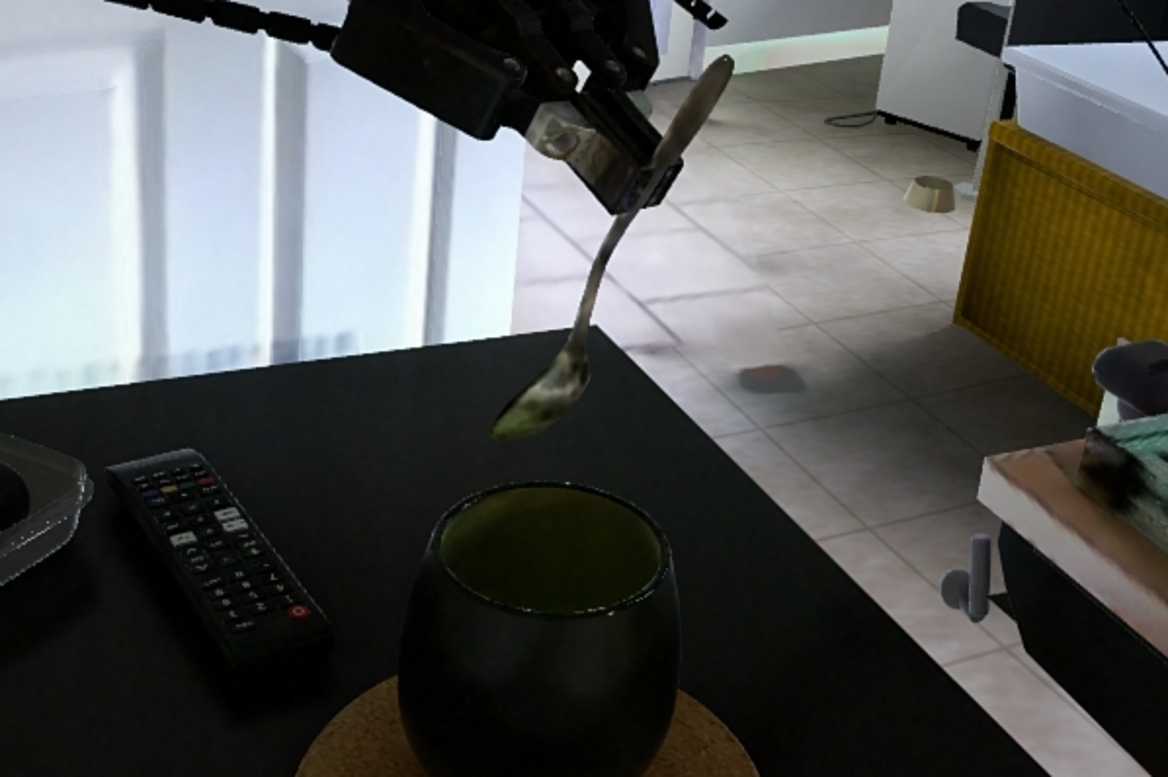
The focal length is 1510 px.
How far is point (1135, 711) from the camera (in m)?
0.85
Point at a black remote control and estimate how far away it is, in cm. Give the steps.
Position in the image: (266, 612)
Endpoints: (180, 587), (260, 533)
Span in pixels = √((260 − 180)² + (587 − 533)²) = 97 px
Physical span ≈ 4.4 cm
Depth = focal length × physical span ÷ span in pixels = 1510 × 4.4 ÷ 97 = 68.5 cm
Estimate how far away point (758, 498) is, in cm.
82.0
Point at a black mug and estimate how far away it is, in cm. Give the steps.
Position in the image: (551, 668)
Endpoints: (398, 661), (681, 661)
Span in pixels = 681 − 398 = 283 px
Physical span ≈ 10.2 cm
Depth = focal length × physical span ÷ span in pixels = 1510 × 10.2 ÷ 283 = 54.4 cm
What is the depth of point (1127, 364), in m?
0.93
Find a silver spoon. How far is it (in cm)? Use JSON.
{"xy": [542, 403], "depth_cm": 52.0}
